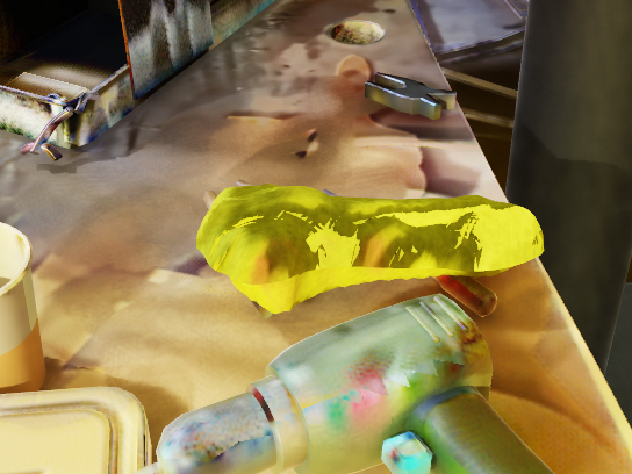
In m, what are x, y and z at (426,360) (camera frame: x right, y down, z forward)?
(0.051, 0.057, 0.460)

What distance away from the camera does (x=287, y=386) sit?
0.451m

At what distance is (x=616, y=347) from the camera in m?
1.313

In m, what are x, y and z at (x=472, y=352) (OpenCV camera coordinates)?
(0.074, 0.055, 0.469)

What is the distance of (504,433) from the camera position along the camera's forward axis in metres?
0.445

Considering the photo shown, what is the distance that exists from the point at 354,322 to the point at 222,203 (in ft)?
0.442

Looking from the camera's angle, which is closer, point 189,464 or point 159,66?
point 189,464

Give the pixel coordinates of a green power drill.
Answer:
(416, 368)

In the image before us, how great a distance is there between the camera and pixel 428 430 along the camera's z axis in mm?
451

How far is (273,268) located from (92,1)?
19.00 inches

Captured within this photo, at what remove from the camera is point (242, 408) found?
0.446 m

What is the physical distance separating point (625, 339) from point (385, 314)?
928 mm

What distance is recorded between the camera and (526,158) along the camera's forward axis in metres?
0.906

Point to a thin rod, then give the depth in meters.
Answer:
(452, 284), 0.583 meters

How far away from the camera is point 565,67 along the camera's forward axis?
82.9 centimetres

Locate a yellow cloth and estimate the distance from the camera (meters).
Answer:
(288, 246), 0.535 meters

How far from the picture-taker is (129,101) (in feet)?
2.541

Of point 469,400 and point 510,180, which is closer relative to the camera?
point 469,400

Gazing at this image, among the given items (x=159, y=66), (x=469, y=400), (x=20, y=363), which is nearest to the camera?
(x=469, y=400)

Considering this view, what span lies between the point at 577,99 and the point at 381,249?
35.9 centimetres
